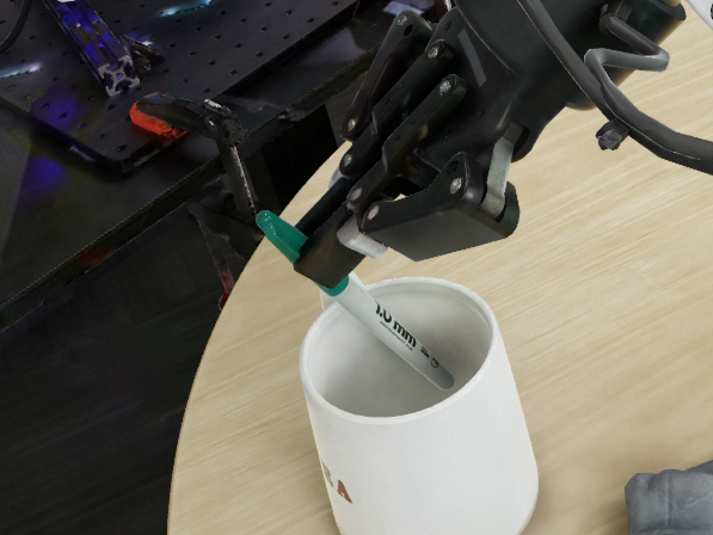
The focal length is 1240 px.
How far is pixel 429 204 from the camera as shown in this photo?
0.440 meters

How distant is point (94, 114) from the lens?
889mm

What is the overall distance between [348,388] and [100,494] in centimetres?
116.2

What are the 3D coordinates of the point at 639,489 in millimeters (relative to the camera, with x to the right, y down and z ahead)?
(125, 98, 543)

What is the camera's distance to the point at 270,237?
49.7 cm

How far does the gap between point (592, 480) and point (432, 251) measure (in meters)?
0.177

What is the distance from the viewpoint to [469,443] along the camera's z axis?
0.511 meters

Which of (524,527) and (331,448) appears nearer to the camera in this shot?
(331,448)

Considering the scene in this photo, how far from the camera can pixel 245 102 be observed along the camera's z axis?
2.878ft

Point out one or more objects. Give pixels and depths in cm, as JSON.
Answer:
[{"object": "grey pen", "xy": [358, 303], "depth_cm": 53.1}]

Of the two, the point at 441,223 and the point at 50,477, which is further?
the point at 50,477

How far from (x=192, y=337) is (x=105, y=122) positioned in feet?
3.318

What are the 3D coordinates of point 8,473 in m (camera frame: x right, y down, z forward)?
(-0.489, 0.290, 1.735)

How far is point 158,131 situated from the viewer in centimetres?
84.3

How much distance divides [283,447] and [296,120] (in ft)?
0.998

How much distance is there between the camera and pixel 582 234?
713mm

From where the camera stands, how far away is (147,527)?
1607 mm

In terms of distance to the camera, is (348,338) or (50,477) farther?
(50,477)
